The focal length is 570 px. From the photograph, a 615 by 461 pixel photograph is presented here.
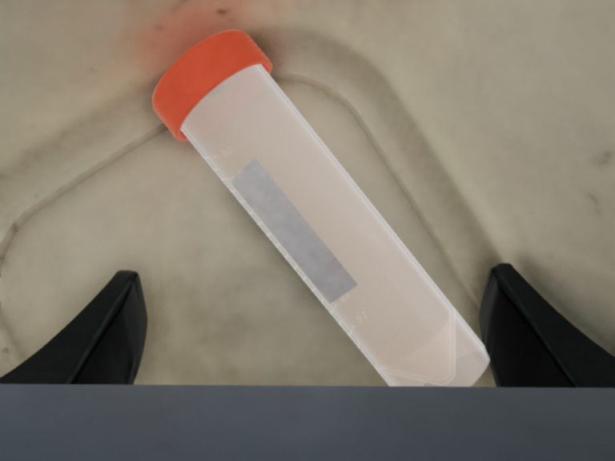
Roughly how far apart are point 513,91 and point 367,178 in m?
0.074

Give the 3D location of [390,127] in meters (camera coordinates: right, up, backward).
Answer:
(0.026, 0.032, -0.175)

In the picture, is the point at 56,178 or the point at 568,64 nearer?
the point at 568,64

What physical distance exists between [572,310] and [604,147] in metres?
0.061

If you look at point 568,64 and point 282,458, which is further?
point 568,64

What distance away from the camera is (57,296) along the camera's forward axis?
7.12 inches

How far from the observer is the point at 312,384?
0.176m

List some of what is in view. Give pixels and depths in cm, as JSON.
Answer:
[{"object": "red capped tube", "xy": [269, 155], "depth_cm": 14.9}]

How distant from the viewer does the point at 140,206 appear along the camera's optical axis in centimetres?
18.1

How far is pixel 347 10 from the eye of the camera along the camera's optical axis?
150 millimetres

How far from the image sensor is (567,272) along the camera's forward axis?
131 mm

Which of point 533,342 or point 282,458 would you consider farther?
point 533,342

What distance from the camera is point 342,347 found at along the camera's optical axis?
0.176 meters

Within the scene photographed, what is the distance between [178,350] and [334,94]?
0.094 m

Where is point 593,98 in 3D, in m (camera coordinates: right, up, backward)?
(0.044, 0.020, -0.087)

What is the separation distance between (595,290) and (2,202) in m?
0.169

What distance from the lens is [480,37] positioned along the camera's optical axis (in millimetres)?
107

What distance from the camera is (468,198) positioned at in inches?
6.45
